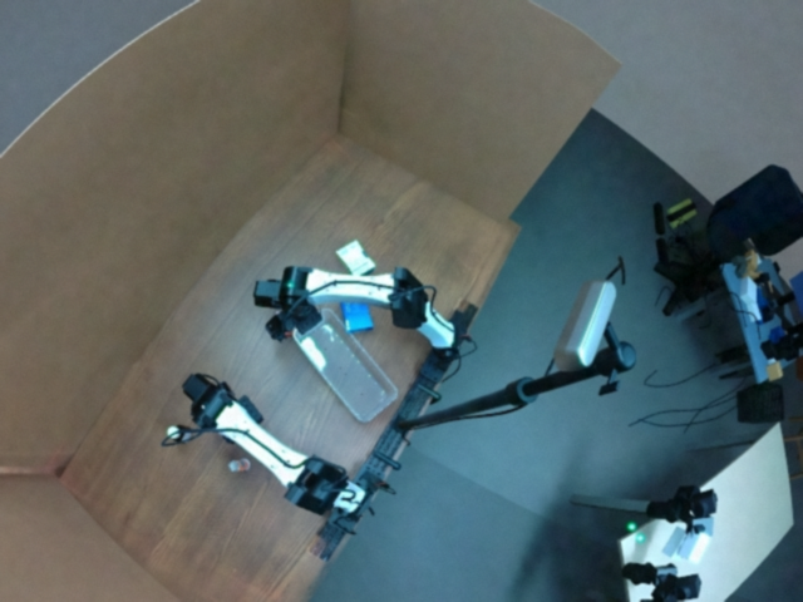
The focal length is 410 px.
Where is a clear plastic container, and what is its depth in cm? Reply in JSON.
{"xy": [377, 394], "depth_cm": 115.1}
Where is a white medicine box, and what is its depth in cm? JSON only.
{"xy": [351, 261], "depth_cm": 124.5}
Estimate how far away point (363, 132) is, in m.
1.405
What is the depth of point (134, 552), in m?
0.829
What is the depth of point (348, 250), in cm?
125.7
